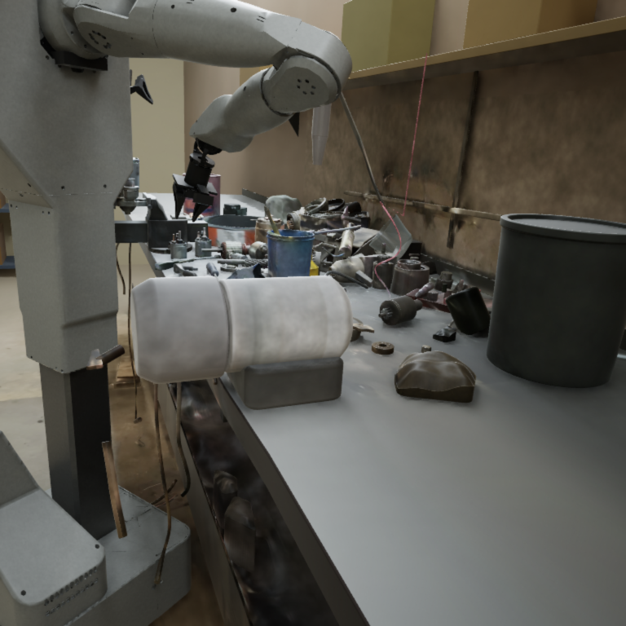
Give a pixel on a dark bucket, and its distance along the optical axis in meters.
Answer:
(548, 276), 0.868 meters

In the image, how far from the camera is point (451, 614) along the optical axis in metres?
0.452

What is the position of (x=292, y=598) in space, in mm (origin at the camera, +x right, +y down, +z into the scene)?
(-49, 673, 1307)

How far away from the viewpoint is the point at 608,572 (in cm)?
50.8

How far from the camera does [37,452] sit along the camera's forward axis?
2.357m

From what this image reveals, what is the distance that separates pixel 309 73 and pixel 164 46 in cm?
28.2

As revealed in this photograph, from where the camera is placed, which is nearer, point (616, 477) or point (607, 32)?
point (616, 477)

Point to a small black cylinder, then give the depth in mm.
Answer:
[478, 317], 1129 mm

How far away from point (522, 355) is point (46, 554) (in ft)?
3.664

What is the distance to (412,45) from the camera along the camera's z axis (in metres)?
1.626

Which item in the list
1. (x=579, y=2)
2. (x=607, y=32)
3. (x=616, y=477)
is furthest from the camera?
(x=579, y=2)

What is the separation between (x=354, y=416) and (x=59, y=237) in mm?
809

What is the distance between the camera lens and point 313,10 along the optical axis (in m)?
2.442

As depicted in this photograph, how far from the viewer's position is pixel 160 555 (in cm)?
142.2

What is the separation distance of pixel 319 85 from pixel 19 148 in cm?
61.1

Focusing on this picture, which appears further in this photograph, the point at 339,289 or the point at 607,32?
the point at 607,32

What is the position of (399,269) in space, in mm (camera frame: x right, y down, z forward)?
(219, -110, 1401)

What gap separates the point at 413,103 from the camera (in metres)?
1.759

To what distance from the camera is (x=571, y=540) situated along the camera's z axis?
54.8 cm
